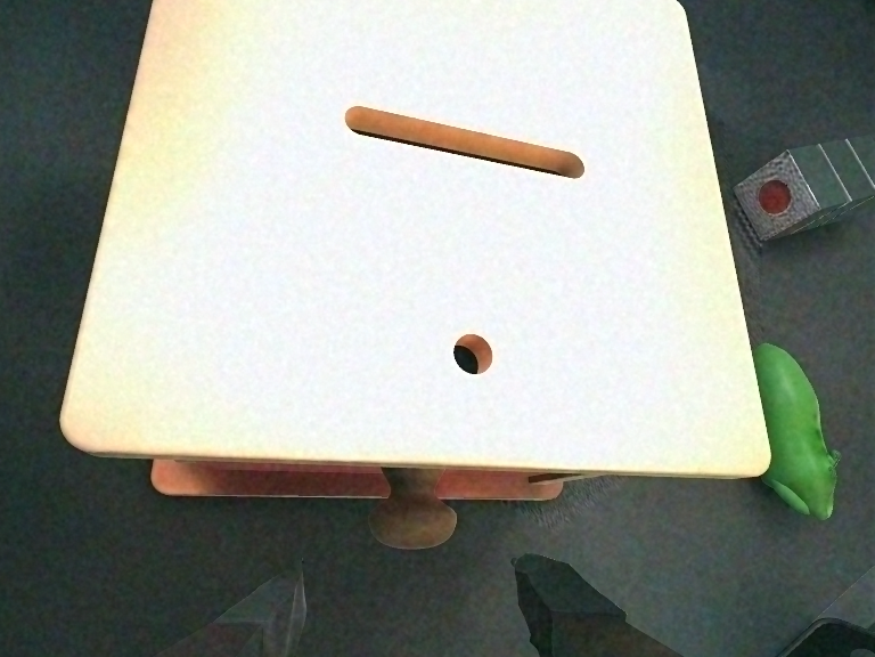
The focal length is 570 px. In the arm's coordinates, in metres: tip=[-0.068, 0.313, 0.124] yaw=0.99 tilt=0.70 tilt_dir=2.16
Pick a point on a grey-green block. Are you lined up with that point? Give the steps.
Grey-green block: pixel (844, 175)
Going straight down, the gripper lands at: (360, 560)
Gap right in the picture ≈ 0.241 m
Gap up in the picture ≈ 0.185 m
Picture right, in the arm's axes = (cos(yaw), sin(yaw)) = (cos(0.99), sin(0.99)) = (0.549, 0.836)
Picture up, in the arm's axes = (-sin(yaw), cos(yaw)) = (-0.836, 0.549)
Move = gap right × picture right + gap up × picture up = 0.241 × (0.549, 0.836) + 0.185 × (-0.836, 0.549) = (-0.022, 0.303) m
Goal = tip + move = (-0.068, 0.313) + (-0.022, 0.303) = (-0.090, 0.616) m
Distance to move = √((-0.022)² + 0.303²) = 0.304 m
Lined up (within 0.02 m)? 0.304 ≥ 0.02, so no
